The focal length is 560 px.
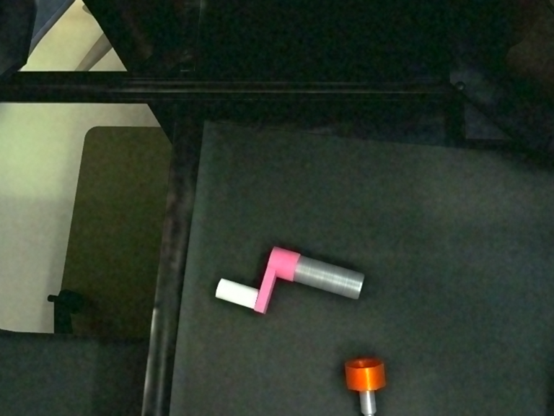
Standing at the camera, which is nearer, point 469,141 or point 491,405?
point 491,405

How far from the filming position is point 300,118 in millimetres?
457

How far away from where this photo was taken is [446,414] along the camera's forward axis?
38.3 centimetres

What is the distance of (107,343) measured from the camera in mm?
583

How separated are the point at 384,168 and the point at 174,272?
180mm

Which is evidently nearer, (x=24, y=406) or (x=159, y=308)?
(x=159, y=308)

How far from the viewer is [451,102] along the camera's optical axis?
1.466 feet

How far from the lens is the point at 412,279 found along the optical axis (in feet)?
1.349

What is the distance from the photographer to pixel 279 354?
40.2 cm

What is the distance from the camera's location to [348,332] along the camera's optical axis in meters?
0.403

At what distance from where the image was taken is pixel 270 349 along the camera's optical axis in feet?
1.323

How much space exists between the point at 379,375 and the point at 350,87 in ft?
0.708

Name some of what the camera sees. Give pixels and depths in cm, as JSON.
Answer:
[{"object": "pink crank-shaped bracket", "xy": [299, 266], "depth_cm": 39.9}]

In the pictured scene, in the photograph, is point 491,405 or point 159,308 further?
point 159,308

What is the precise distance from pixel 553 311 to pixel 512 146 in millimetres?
128

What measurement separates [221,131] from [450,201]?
18.8 centimetres

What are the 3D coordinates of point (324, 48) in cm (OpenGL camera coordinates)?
(4.0, 13.4, -47.5)

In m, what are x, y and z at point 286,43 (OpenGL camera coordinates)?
(0.008, 0.139, -0.479)
